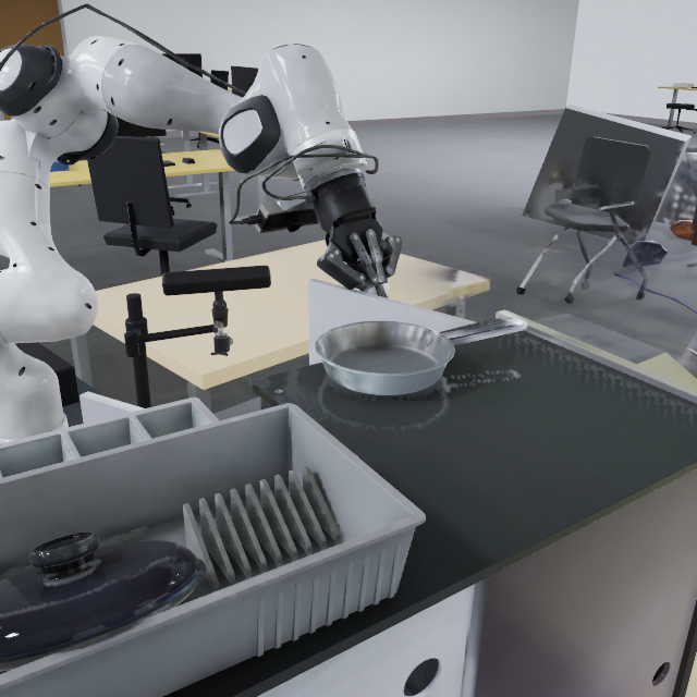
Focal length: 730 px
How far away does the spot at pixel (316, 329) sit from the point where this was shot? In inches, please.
38.0
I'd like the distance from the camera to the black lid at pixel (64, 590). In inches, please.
12.5
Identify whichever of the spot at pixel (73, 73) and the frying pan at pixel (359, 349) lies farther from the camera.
spot at pixel (73, 73)
